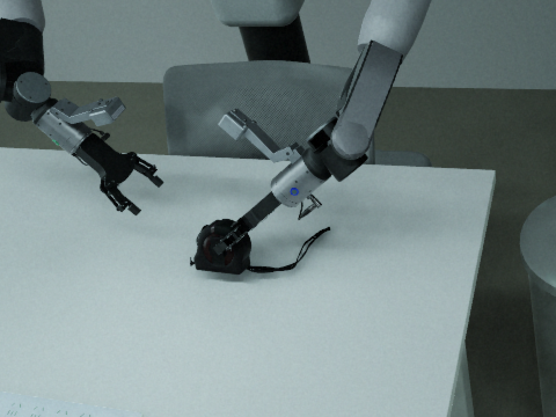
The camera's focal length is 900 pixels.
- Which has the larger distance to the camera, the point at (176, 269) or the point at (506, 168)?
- The point at (506, 168)
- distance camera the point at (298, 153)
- 1.38 m
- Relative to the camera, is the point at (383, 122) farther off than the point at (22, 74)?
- Yes
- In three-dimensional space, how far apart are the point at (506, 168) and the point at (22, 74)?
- 1.58 m
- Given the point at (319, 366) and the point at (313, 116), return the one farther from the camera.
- The point at (313, 116)
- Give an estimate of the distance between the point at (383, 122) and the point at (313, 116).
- 1.27 m
